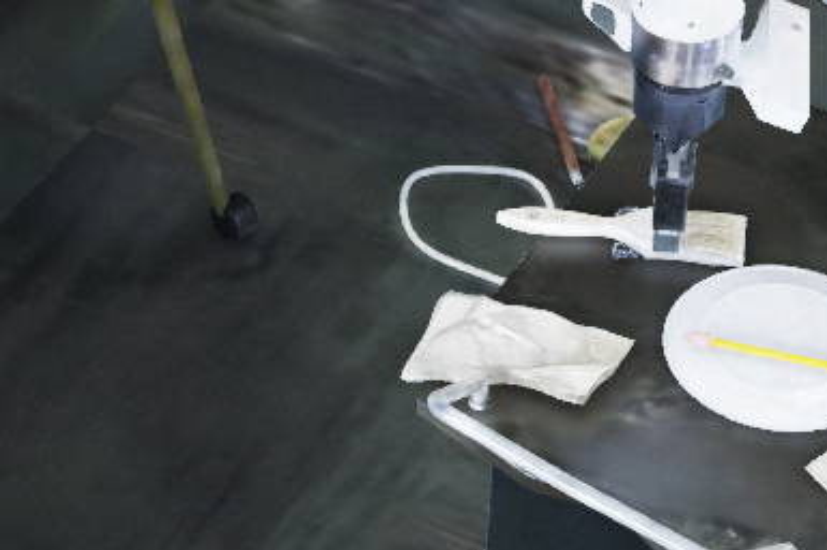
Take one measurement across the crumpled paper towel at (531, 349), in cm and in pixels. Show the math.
Physical size ≈ 16.0 cm
Endpoints: (425, 334), (620, 362)
Size in the image = √((620 − 425)² + (362 − 334)²) = 197 px
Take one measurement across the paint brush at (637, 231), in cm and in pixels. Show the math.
Physical size ≈ 20.4 cm
Endpoints: (498, 221), (744, 240)
Size in the image = √((744 − 498)² + (240 − 221)²) = 247 px
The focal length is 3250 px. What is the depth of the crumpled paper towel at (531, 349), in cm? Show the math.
Depth = focal length × physical size ÷ size in the image = 3250 × 16.0 ÷ 197 = 264.0 cm
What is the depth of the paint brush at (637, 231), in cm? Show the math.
Depth = focal length × physical size ÷ size in the image = 3250 × 20.4 ÷ 247 = 268.4 cm
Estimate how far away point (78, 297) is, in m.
3.623
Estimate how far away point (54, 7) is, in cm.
398.1
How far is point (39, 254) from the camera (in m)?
3.668
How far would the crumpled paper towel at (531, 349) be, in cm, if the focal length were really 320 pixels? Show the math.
Depth = focal length × physical size ÷ size in the image = 320 × 16.0 ÷ 197 = 26.0 cm
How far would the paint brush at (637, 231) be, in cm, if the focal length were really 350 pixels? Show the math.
Depth = focal length × physical size ÷ size in the image = 350 × 20.4 ÷ 247 = 28.9 cm
